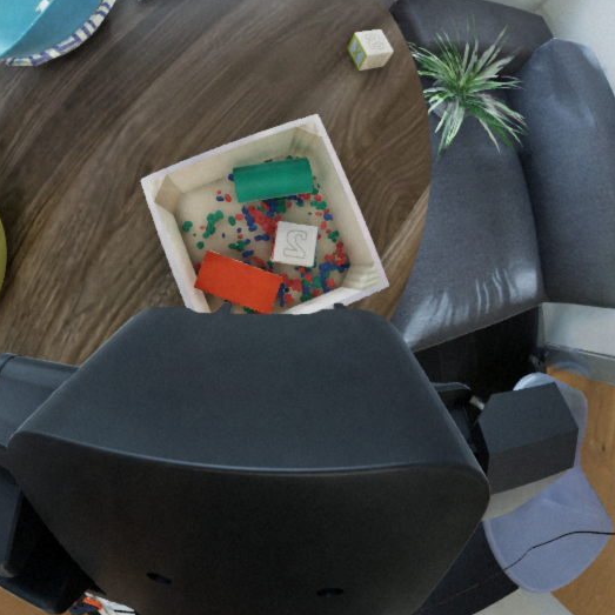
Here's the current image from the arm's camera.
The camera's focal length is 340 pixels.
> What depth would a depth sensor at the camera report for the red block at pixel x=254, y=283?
24.6 cm
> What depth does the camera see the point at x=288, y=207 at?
26.9 cm
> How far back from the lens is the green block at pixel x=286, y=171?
24.0 cm
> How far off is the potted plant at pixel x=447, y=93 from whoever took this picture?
79.0 cm
